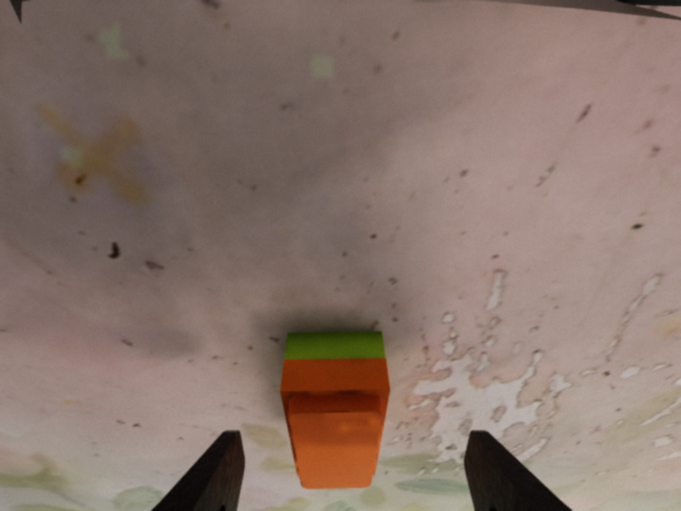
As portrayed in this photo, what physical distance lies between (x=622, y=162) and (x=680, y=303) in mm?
62

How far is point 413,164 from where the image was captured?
0.073 meters

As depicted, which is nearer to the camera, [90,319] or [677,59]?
[677,59]

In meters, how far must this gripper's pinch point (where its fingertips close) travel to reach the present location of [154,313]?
0.071

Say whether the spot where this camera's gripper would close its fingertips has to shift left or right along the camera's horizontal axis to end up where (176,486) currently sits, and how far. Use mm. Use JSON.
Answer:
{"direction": "left", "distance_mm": 40}

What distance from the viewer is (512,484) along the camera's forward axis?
0.072m

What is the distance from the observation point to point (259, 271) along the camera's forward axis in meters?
0.091

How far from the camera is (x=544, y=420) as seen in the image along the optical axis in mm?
147

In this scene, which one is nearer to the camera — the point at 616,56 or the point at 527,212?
the point at 616,56

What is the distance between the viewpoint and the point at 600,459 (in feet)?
0.576

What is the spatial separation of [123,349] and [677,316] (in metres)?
0.179

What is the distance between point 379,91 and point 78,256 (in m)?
0.085

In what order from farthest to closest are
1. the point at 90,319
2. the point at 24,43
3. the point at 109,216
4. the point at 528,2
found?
the point at 90,319 → the point at 109,216 → the point at 24,43 → the point at 528,2

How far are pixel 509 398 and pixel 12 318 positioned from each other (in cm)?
17.5

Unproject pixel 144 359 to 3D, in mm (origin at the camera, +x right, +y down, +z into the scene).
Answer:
(-67, 36, 114)

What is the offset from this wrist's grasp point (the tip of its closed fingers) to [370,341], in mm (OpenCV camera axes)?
(5, -29, 6)

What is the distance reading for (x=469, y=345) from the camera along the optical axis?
11.3 centimetres

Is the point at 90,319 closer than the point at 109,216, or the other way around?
the point at 109,216

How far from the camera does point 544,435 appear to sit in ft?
0.514

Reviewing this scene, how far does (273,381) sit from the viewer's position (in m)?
0.124

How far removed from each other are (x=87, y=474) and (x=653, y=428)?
0.281 meters

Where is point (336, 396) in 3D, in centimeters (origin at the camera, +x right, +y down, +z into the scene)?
(-0.1, 3.9, 9.2)

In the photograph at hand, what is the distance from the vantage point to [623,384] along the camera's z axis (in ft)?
0.427

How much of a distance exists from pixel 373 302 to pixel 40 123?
87mm

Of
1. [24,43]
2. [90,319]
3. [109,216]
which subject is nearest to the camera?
[24,43]

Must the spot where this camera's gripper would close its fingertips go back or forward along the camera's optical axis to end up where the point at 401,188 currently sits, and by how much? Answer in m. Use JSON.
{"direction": "back", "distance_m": 0.021}

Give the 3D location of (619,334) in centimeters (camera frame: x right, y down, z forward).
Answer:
(9.3, 2.6, 11.1)
